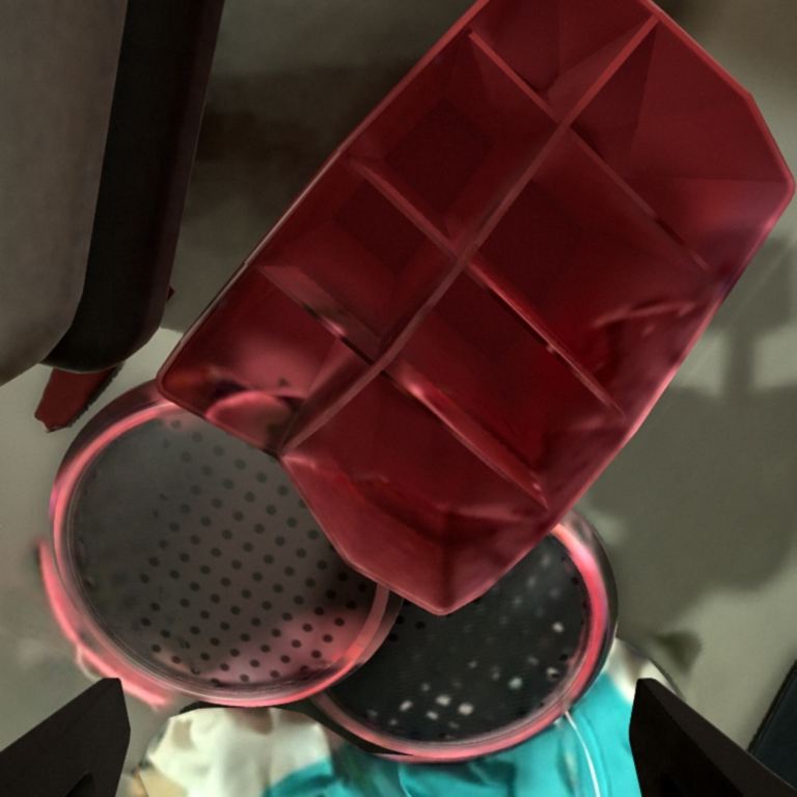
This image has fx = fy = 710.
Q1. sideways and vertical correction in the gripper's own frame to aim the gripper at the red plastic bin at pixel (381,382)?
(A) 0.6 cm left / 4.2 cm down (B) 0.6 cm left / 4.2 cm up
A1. A

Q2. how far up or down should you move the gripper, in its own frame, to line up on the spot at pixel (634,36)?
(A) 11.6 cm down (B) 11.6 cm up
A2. B

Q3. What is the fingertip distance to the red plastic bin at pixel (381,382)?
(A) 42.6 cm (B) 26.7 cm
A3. B

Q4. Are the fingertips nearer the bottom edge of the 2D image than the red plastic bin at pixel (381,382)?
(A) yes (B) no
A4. A

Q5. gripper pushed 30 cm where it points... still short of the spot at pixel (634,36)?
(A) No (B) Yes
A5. A

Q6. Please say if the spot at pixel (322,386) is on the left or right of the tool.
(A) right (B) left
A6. B

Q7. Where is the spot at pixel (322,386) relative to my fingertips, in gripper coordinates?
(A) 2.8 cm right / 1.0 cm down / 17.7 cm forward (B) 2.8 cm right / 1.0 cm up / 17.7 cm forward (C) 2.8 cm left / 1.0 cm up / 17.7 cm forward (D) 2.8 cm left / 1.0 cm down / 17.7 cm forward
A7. D

